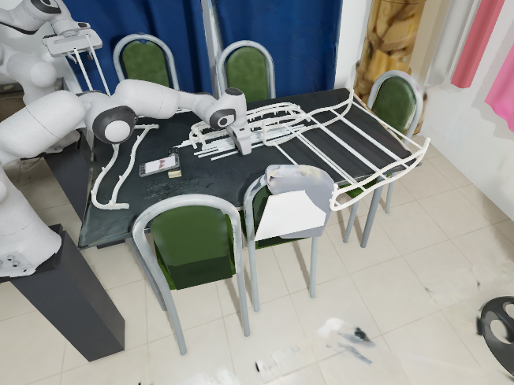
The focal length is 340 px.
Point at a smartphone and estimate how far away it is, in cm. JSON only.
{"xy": [171, 162], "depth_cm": 138.6}
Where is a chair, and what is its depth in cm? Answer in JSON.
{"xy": [189, 227], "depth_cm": 107.4}
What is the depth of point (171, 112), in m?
1.099
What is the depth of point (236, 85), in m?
1.995
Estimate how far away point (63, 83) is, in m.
1.938
